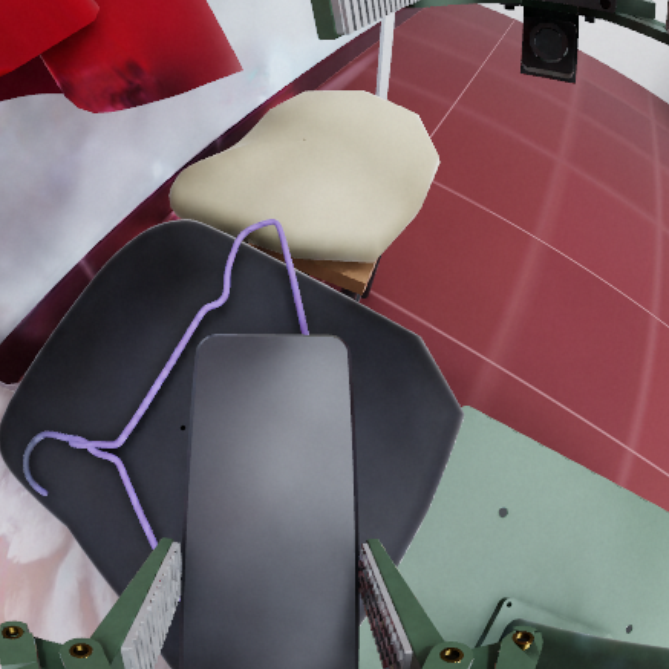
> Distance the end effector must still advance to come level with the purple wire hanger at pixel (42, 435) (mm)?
roughly 159 millimeters
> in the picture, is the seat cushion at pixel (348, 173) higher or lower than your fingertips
higher
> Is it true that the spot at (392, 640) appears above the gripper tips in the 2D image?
no
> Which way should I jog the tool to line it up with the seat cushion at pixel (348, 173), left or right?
right
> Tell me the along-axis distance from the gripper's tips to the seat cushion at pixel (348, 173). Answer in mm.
roughly 297 millimeters
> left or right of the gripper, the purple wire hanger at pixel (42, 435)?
left
